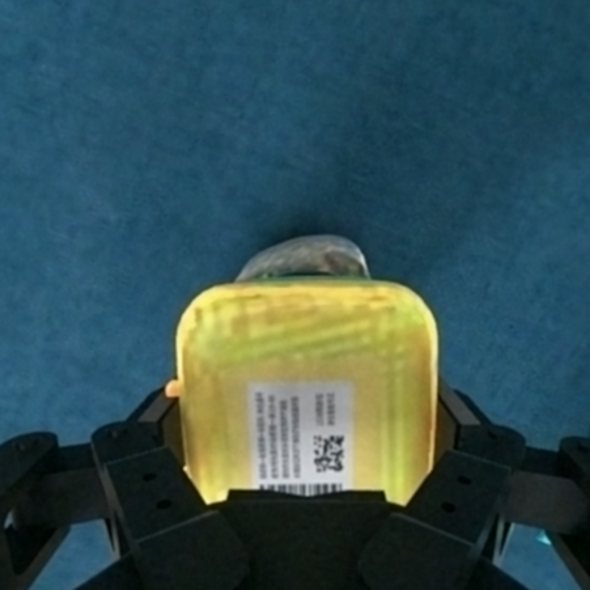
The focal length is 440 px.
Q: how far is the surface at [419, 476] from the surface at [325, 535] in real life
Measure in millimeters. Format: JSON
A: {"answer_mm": 56}
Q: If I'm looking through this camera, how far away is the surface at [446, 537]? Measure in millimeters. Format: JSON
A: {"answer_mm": 59}
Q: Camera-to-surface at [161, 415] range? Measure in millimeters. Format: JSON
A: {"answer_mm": 115}
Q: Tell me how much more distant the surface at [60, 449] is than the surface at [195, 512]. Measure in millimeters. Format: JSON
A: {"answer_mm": 38}
